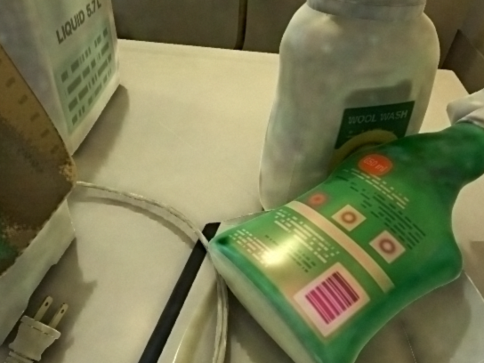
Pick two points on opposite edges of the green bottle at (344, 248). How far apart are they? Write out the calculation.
Physical size ≈ 19.8 cm
Endpoints: (261, 326), (476, 125)
Size in pixels = √((476 - 261)² + (326 - 125)²) = 294 px
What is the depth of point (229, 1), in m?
0.845
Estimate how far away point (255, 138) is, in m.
0.459
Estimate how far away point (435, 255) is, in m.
0.227
